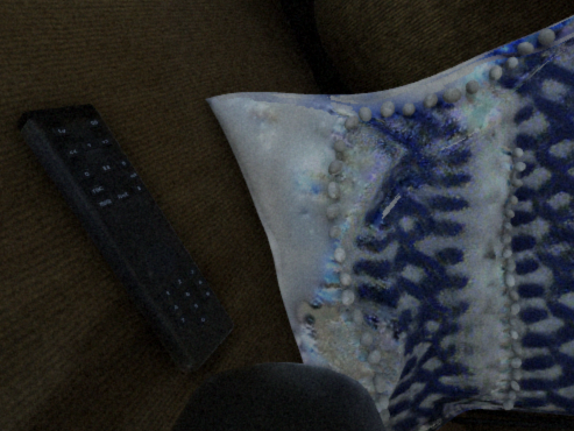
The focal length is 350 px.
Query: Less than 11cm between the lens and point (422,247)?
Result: no
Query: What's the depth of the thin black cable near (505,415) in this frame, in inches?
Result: 13.6in
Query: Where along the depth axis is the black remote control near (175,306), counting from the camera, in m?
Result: 0.215m
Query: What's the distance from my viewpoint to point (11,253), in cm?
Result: 17.7cm
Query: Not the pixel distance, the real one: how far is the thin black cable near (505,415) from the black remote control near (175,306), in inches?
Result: 13.5in
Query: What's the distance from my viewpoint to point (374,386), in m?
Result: 0.273m
